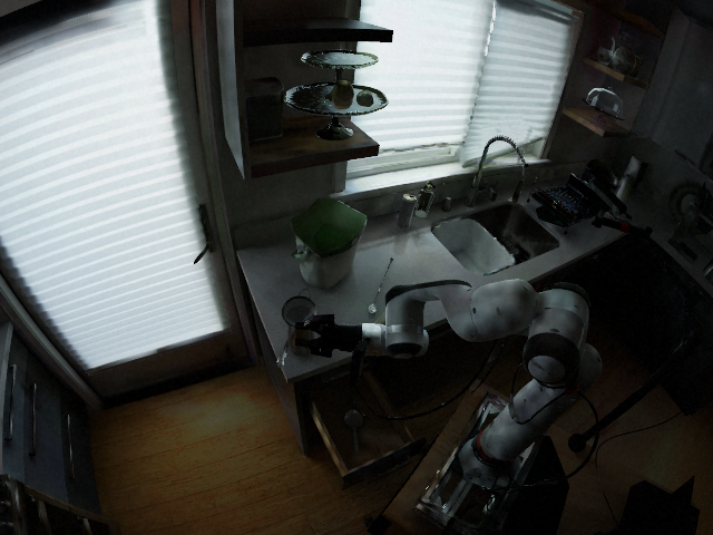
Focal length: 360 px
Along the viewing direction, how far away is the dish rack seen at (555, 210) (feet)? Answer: about 6.0 ft
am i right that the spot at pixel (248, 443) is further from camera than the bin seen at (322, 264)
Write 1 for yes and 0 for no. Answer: 1
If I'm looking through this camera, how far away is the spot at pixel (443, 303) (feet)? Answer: about 2.4 ft
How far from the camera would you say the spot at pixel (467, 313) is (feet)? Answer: about 2.2 ft
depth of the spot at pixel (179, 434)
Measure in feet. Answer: about 5.5 ft
